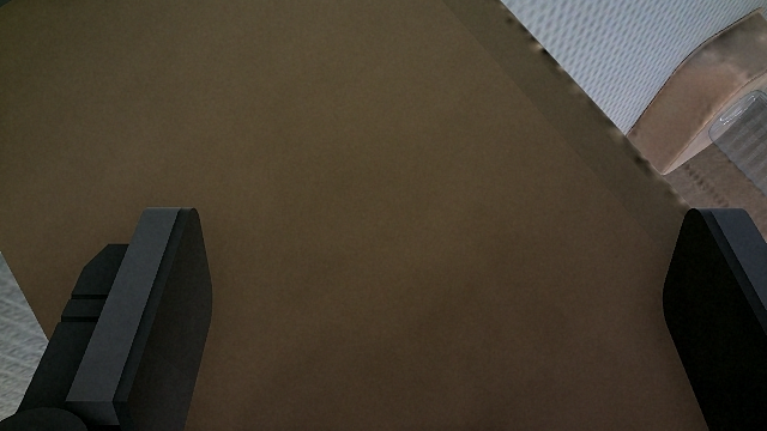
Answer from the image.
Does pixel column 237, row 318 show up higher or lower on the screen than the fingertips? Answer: lower
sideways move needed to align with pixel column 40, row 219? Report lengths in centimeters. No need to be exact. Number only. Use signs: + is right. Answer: -8
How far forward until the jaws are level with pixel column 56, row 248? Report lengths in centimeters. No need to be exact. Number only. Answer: 3
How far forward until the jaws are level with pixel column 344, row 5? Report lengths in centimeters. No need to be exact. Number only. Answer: 8
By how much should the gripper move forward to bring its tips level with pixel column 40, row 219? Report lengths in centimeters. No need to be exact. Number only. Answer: 4
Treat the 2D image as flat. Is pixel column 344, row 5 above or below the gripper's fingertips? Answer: above
